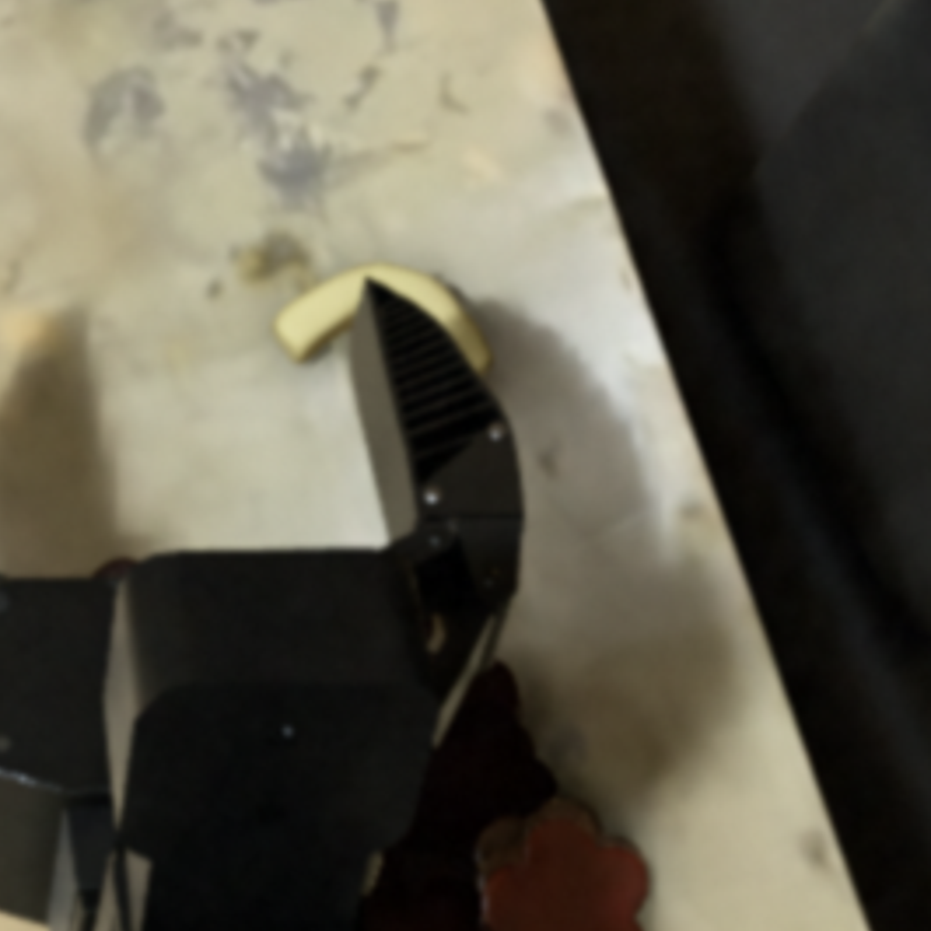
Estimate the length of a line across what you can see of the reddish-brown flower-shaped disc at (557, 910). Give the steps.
Real size ≈ 3.9 cm
Endpoints: (480, 910), (643, 910)
Size in the image = 643 - 480 = 163 px
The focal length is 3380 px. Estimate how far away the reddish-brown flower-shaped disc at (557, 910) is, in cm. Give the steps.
Distance = focal length × real size / size in the image = 3380 × 3.9 / 163 = 80.9 cm
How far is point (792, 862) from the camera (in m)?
0.802
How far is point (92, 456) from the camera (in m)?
0.822
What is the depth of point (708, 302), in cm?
118.0
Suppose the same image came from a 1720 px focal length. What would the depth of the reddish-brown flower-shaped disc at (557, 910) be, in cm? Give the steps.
Distance = focal length × real size / size in the image = 1720 × 3.9 / 163 = 41.2 cm
